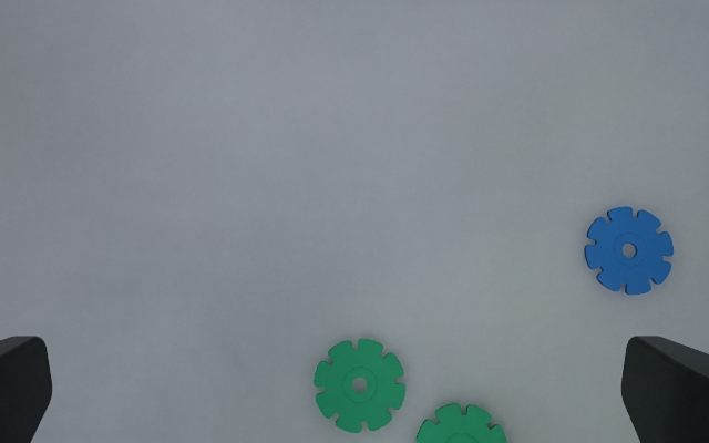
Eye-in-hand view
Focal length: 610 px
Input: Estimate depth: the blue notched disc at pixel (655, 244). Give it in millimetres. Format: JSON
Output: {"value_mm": 230}
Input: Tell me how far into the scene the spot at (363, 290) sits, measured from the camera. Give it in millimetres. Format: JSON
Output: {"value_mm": 228}
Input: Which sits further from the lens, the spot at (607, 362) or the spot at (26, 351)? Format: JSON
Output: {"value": "spot at (607, 362)"}
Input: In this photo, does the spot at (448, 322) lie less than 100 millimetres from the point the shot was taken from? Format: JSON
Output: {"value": false}
